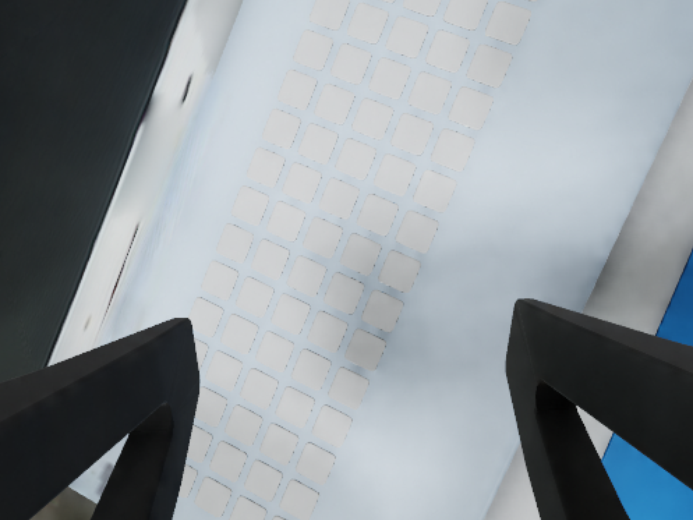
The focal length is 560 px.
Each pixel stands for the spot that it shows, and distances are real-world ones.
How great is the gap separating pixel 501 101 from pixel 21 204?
0.193 metres

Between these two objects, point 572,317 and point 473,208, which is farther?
point 473,208

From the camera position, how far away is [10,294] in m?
0.216

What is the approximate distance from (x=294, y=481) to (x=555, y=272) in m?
0.148

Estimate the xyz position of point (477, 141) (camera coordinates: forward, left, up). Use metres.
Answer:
(0.237, -0.056, 0.051)

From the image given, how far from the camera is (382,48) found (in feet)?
0.810

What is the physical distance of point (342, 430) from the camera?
247 mm

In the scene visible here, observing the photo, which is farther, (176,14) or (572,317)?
(176,14)

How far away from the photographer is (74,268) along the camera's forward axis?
238 millimetres

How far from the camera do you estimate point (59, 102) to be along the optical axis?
0.665ft

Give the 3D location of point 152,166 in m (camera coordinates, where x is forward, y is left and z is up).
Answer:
(0.253, 0.088, 0.042)

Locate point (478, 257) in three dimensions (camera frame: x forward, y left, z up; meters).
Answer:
(0.237, -0.056, 0.001)

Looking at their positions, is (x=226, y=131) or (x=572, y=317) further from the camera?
(x=226, y=131)

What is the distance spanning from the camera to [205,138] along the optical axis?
265 mm

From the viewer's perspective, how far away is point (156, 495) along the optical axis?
0.245ft

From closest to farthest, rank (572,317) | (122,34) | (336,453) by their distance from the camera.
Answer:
(572,317)
(122,34)
(336,453)

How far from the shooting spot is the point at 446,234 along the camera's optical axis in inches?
9.44

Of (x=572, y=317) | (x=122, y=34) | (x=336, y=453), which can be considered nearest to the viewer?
(x=572, y=317)

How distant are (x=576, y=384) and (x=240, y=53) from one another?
238 mm

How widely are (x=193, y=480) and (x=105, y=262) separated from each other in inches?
4.33

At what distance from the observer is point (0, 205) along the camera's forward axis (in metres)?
0.199

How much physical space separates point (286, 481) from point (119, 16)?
206 mm

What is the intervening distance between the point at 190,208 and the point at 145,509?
207 millimetres
